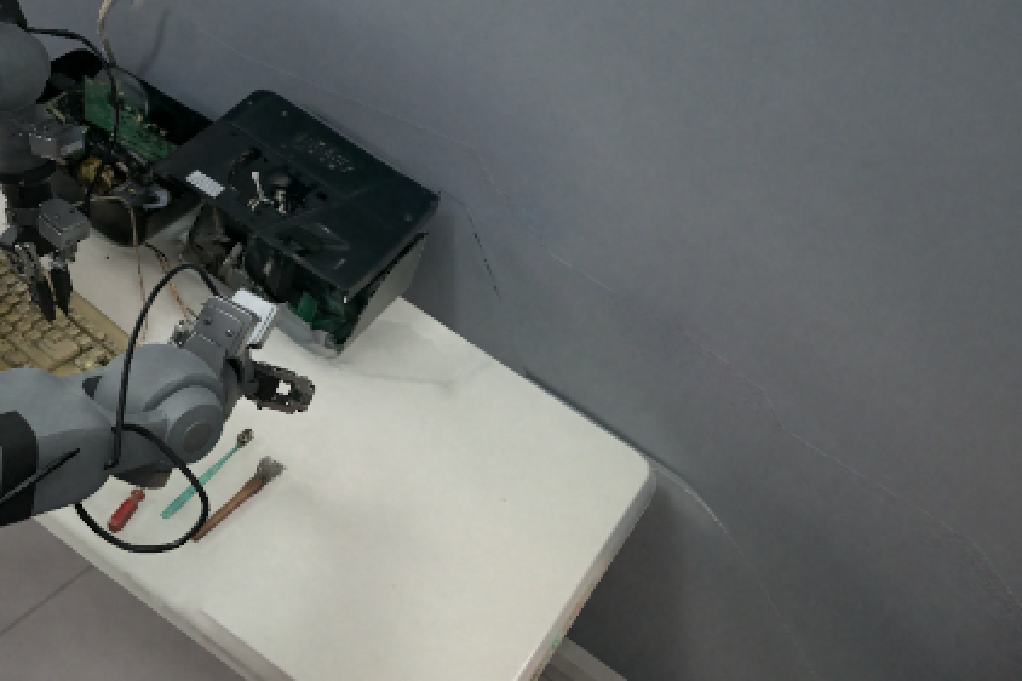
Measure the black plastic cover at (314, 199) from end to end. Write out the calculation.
True span: about 30.7 cm
Edge pixels: (203, 129), (399, 253)
Span in the image = sqrt((399 - 203)^2 + (253 - 129)^2) = 232 px
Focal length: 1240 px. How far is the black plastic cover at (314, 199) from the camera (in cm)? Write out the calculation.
Distance from the camera = focal length * true span / span in the image = 1240 * 30.7 / 232 = 164.1 cm
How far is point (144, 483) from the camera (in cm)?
94.3
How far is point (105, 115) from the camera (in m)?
1.722
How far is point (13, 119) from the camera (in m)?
1.335
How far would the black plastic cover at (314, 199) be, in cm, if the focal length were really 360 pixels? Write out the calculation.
Distance from the camera = focal length * true span / span in the image = 360 * 30.7 / 232 = 47.6 cm
